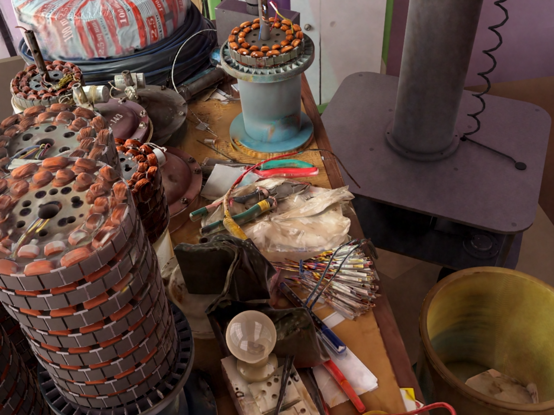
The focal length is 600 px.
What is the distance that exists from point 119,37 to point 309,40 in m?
0.361

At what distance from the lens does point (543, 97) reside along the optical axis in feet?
7.900

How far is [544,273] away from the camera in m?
1.768

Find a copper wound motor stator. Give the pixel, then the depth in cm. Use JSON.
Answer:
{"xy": [282, 39], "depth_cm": 94.6}

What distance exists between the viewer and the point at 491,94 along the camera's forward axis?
7.992 feet

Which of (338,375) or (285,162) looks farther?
(285,162)

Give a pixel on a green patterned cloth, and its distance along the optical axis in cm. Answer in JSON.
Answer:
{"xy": [223, 261], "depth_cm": 70.5}

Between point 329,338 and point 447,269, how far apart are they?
3.122 feet

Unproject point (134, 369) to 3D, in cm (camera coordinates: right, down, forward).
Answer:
(-12.2, 13.9, 51.3)

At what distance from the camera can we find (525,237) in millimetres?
1872

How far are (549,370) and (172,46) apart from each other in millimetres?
906

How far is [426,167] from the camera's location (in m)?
1.503

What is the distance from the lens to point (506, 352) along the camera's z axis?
1.127 m

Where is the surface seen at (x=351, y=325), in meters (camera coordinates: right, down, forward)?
(0.098, 0.156, 0.784)

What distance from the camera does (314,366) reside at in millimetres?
731

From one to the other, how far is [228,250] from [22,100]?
1.764 feet

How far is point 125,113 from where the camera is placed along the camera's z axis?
957 millimetres

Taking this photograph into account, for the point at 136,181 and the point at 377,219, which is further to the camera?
the point at 377,219

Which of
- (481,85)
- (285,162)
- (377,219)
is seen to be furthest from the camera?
(481,85)
